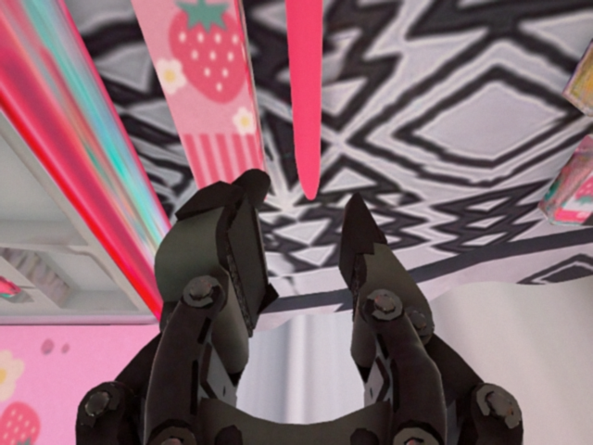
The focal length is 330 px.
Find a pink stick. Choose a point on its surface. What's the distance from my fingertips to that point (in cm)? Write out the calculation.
Where the fingertips would meet: at (306, 210), depth: about 13.2 cm
Pink stick: at (299, 32), depth: about 13.8 cm
Forward = object depth - fingertip depth = 13.8 - 13.2 = 0.6 cm
Right of the fingertips: about -0.3 cm
Down from the fingertips: about -7.5 cm
Straight-line distance = sqrt(forward^2 + right^2 + down^2) = sqrt(0.6^2 + (-0.3)^2 + (-7.5)^2) = 7.5 cm
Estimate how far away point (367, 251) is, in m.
0.10
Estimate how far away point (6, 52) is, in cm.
11.6
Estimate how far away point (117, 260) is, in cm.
17.9
